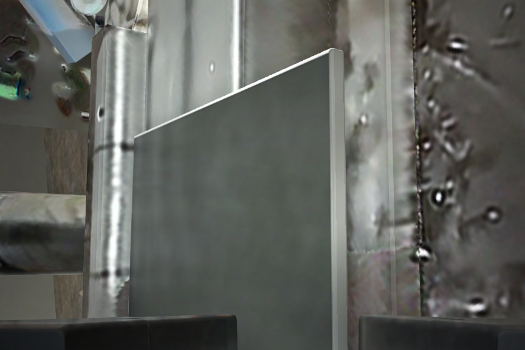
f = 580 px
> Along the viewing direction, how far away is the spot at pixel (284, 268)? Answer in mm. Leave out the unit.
139
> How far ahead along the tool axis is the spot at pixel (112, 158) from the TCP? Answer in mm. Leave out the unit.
103
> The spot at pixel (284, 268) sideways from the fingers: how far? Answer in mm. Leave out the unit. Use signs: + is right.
-3
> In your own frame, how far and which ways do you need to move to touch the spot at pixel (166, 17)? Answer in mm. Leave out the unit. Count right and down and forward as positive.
-53, -84, +109
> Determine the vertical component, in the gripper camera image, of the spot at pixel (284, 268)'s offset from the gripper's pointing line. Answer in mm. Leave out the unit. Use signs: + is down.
-11
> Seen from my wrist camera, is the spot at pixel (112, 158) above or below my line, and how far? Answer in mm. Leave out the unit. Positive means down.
-29
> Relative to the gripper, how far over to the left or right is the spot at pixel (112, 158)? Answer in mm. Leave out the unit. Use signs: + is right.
-75
